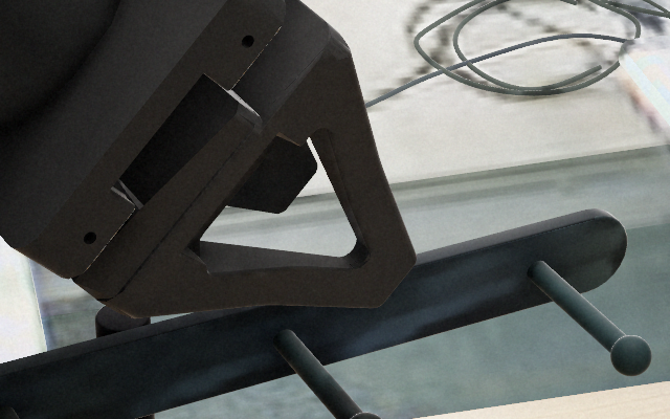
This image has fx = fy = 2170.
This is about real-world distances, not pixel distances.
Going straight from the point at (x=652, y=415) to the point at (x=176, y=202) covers 39.6 cm.
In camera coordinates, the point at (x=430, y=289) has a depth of 50.1 cm.
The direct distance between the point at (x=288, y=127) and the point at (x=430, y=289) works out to 10.6 cm.
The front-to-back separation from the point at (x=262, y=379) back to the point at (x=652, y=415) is 27.4 cm.
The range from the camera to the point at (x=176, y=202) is 40.2 cm.
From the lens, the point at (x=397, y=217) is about 45.3 cm away.
